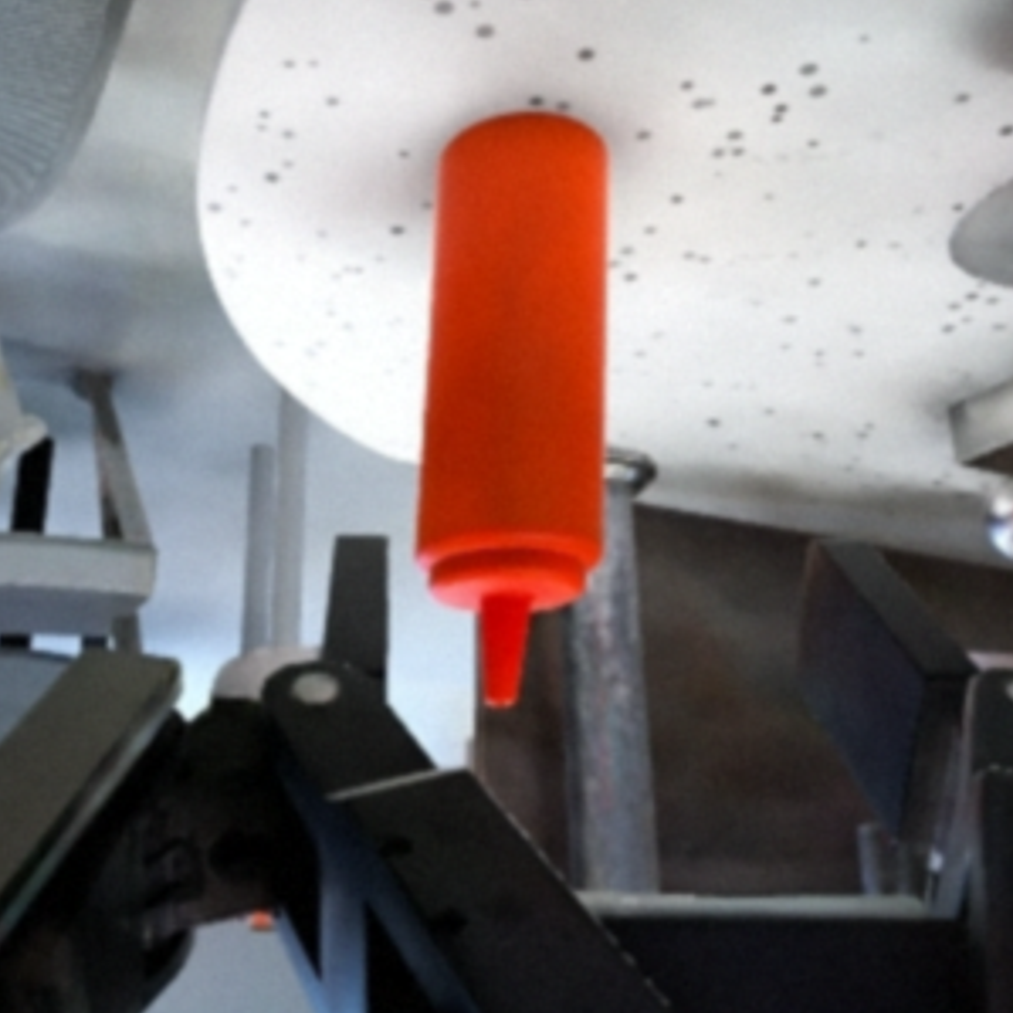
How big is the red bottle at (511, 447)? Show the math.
Physical size ~ 11.1 cm
Opposite edges: (503, 704), (522, 112)
Apparent size = sqrt((522 - 503)**2 + (704 - 112)**2) = 592 px
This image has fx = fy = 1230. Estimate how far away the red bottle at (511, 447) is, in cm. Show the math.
Depth = focal length * physical size / apparent size = 1230 * 11.1 / 592 = 23.1 cm
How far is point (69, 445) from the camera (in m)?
1.914
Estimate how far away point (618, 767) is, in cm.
37.0
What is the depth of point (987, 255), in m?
0.283
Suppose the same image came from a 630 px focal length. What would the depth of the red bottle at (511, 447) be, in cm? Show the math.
Depth = focal length * physical size / apparent size = 630 * 11.1 / 592 = 11.8 cm
